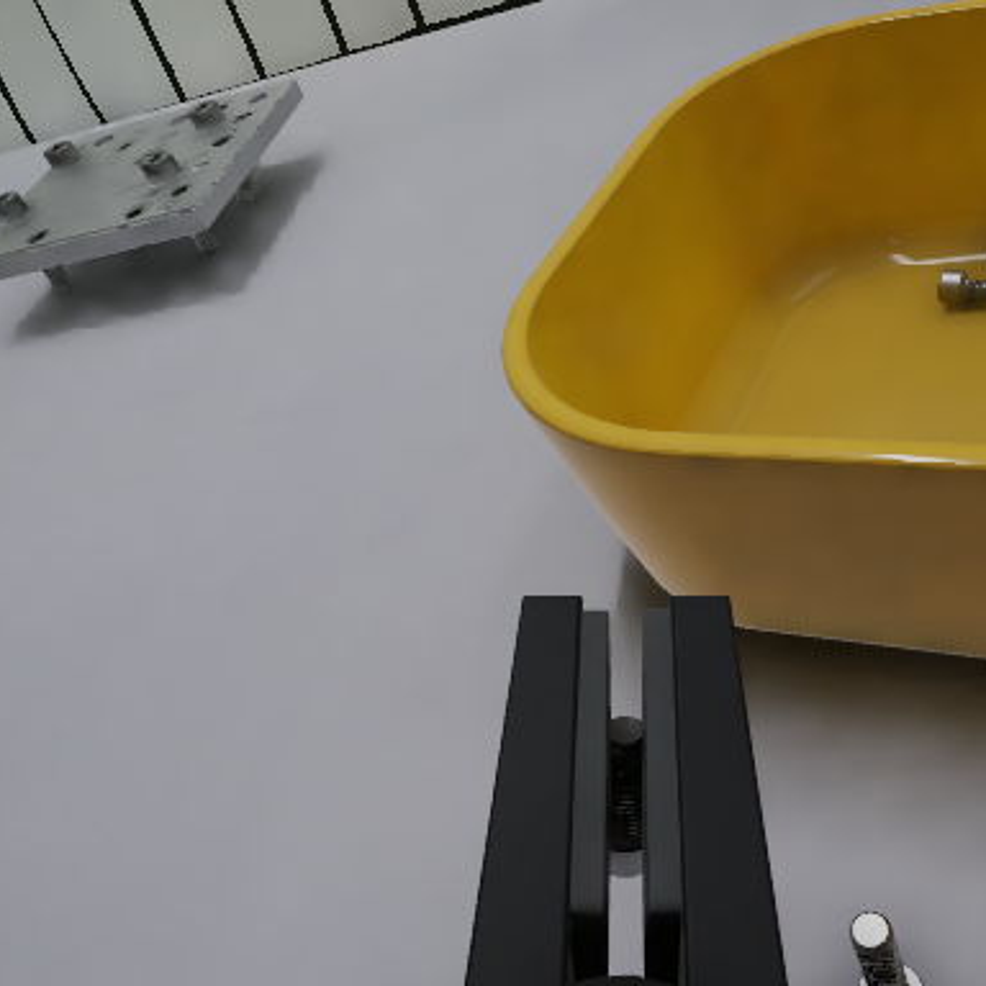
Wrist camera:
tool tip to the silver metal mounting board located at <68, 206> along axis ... 33 cm
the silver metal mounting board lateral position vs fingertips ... left by 23 cm
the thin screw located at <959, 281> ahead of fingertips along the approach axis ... 16 cm
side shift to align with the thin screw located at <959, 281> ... right by 8 cm
